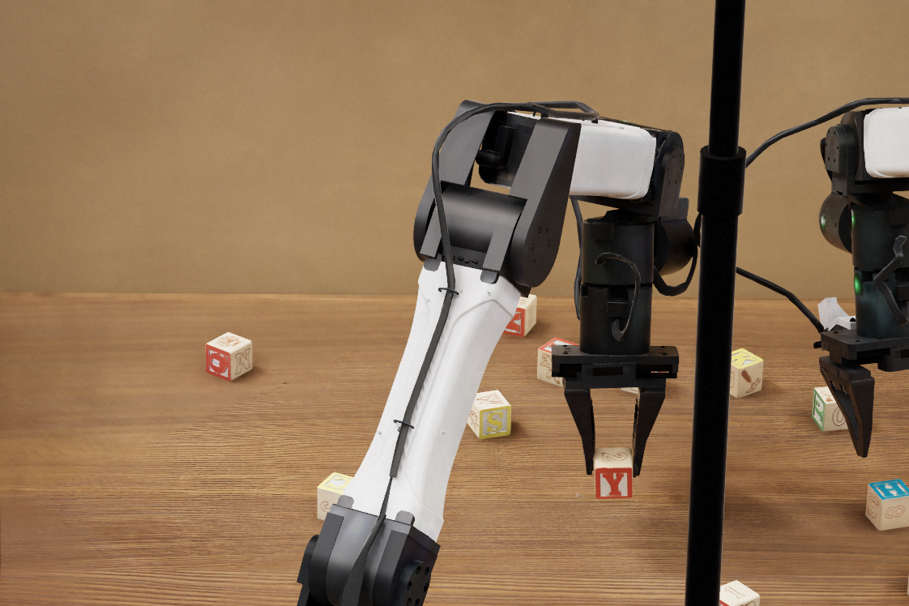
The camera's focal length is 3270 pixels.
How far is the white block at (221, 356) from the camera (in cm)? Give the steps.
Physical size ≈ 4.1 cm
Opposite edges: (205, 357), (251, 355)
Size in the image = √((251 - 205)² + (357 - 355)²) = 46 px
Distance from the camera = focal length · physical size / size in the image = 3270 · 4.1 / 46 = 291.5 cm
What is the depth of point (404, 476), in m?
2.330
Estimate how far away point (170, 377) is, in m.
2.924
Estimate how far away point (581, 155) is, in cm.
245.8
